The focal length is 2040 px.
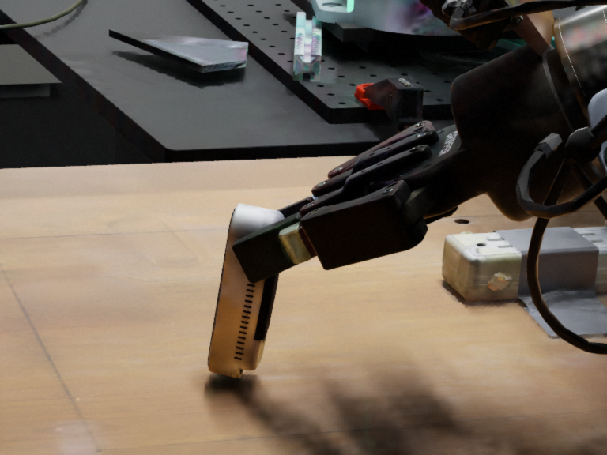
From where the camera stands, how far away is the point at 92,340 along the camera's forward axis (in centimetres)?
106.3

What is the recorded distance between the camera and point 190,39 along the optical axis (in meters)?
1.632

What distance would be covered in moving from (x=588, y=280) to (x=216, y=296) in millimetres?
212

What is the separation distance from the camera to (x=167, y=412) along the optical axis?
0.978 m

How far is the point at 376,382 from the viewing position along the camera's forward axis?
102.6cm

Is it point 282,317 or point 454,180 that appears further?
point 282,317

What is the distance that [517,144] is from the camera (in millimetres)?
922

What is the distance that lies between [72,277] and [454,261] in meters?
0.216

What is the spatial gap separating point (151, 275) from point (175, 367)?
0.455 feet

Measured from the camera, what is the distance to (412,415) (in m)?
0.988

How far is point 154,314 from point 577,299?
0.240 meters

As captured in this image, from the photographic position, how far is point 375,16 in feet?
5.222

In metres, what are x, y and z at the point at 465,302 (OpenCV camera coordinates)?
(0.091, 0.042, 1.143)

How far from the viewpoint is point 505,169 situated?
926 millimetres

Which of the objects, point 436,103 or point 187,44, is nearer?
point 436,103

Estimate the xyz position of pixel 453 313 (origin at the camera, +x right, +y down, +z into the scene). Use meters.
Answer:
(0.083, 0.047, 1.126)

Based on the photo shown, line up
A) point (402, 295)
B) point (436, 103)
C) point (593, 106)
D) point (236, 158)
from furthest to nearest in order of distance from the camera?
point (436, 103)
point (236, 158)
point (402, 295)
point (593, 106)
